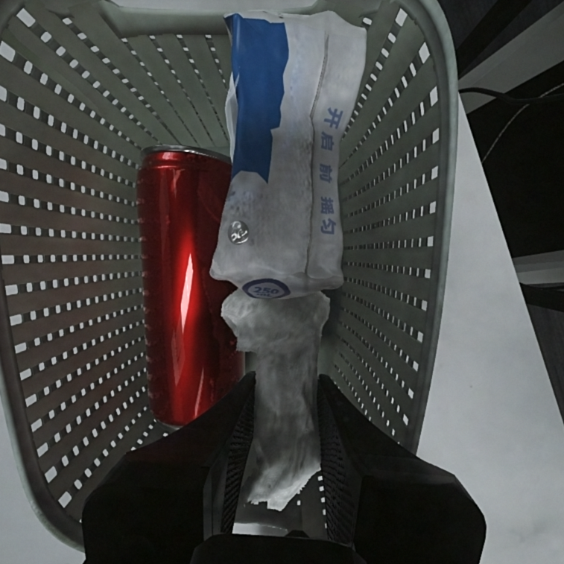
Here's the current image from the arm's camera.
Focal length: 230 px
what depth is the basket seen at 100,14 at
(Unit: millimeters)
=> Approximately 80 millimetres
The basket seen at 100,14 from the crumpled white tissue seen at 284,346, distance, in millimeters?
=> Approximately 136 millimetres
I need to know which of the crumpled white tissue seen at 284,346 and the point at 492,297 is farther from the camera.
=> The point at 492,297
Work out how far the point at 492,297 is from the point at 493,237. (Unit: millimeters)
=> Approximately 43 millimetres
